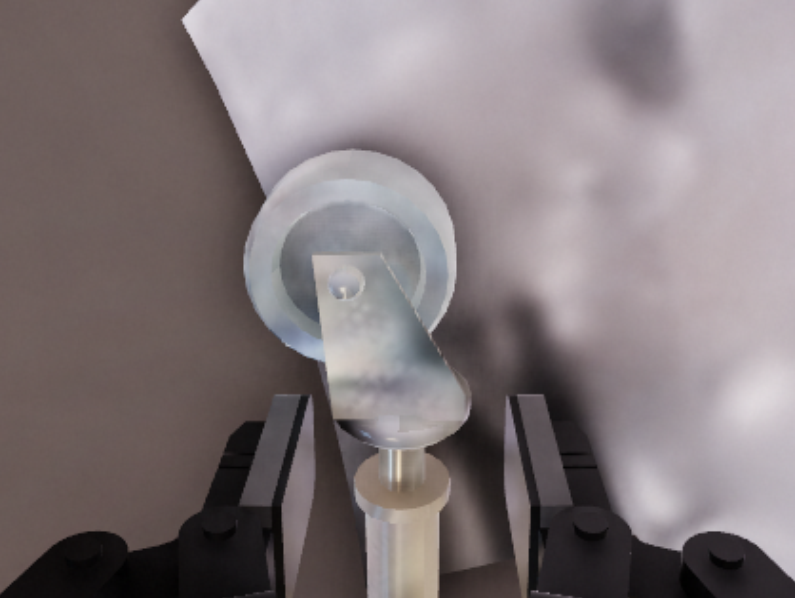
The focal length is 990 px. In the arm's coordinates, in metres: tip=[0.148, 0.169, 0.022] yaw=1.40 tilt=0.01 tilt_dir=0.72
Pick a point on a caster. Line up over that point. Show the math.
Caster: at (349, 214)
Where the gripper would land: (409, 442)
Offset right in the image: about -0.010 m
Offset up in the image: about 0.045 m
Image right, in the arm's axes = (cos(yaw), sin(yaw)) = (cos(1.40), sin(1.40)) = (0.170, 0.985)
Image up, in the arm's axes = (-sin(yaw), cos(yaw)) = (-0.985, 0.170)
Move = offset right * image right + offset up * image up = -0.010 * (0.170, 0.985) + 0.045 * (-0.985, 0.170) = (-0.046, -0.002) m
Target = tip + move = (0.148, 0.169) + (-0.046, -0.002) = (0.102, 0.167) m
Length of the move = sqrt((-0.046)^2 + (-0.002)^2) = 0.046 m
Already lined up (within 0.02 m)? 0.046 >= 0.02, so no
